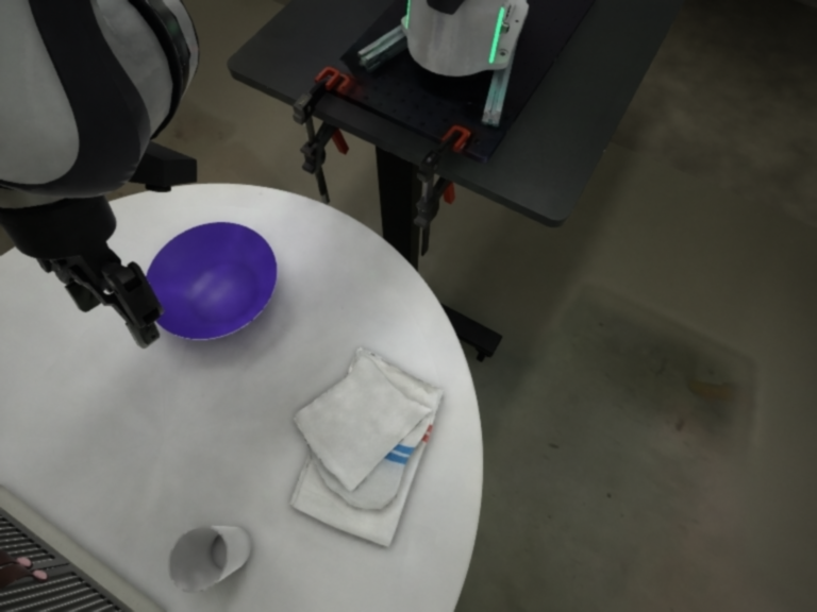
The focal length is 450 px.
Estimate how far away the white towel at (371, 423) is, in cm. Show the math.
Physical span: about 15.6 cm
Edge pixels: (324, 480), (399, 391)
Span in pixels = sqrt((399 - 324)^2 + (480 - 391)^2) = 116 px
Depth = focal length * physical span / span in pixels = 450 * 15.6 / 116 = 60.5 cm
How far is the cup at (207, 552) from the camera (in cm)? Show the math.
Physical span: about 10.3 cm
Edge pixels: (170, 577), (243, 529)
Span in pixels = sqrt((243 - 170)^2 + (577 - 529)^2) = 87 px
Depth = focal length * physical span / span in pixels = 450 * 10.3 / 87 = 53.3 cm
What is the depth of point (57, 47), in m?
0.188
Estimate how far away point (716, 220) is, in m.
1.667
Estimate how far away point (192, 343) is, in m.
0.700
